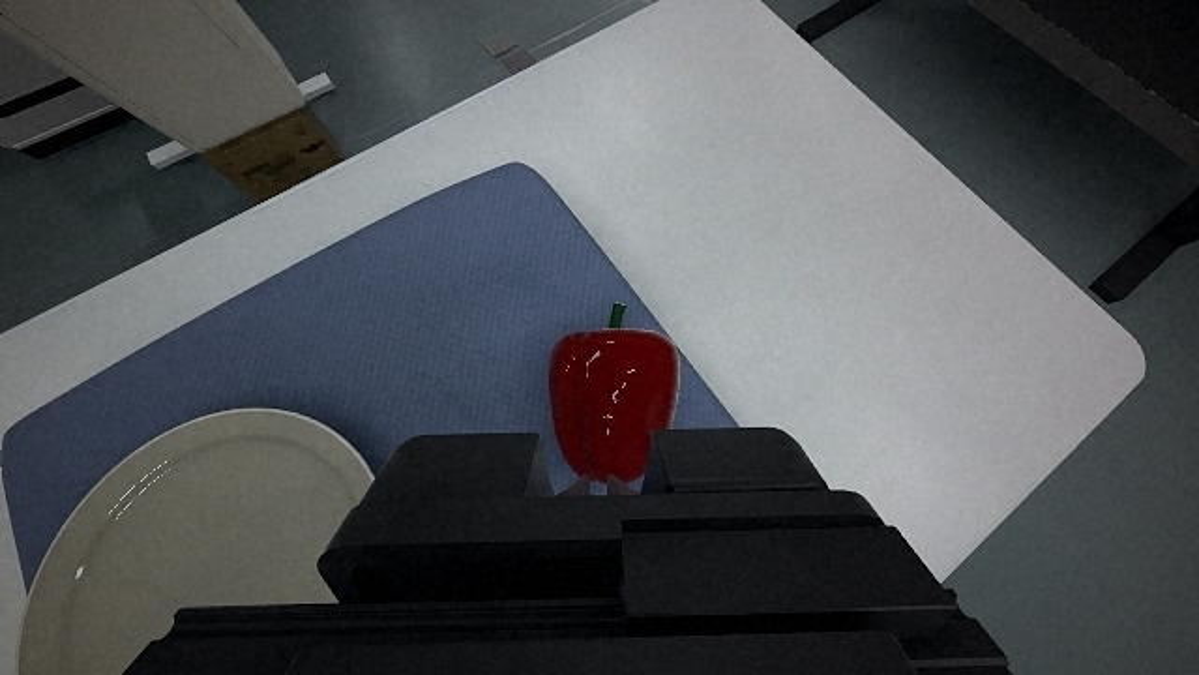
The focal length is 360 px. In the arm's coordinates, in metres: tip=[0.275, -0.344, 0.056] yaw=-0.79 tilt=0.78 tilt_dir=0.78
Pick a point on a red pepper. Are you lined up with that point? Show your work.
Red pepper: at (611, 434)
Going straight down, the gripper lands at: (597, 475)
Offset right in the image ≈ 0.008 m
Offset up in the image ≈ 0.021 m
Image right, in the arm's axes = (cos(yaw), sin(yaw)) = (cos(-0.79), sin(-0.79)) = (0.704, -0.710)
Image up, in the arm's axes = (-sin(yaw), cos(yaw)) = (0.710, 0.704)
Move = offset right × image right + offset up × image up = 0.008 × (0.704, -0.710) + 0.021 × (0.710, 0.704) = (0.021, 0.009) m
Goal = tip + move = (0.275, -0.344) + (0.021, 0.009) = (0.296, -0.335) m
Distance to move = √(0.021² + 0.009²) = 0.023 m
Lined up (within 0.02 m)? 0.023 ≥ 0.02, so no
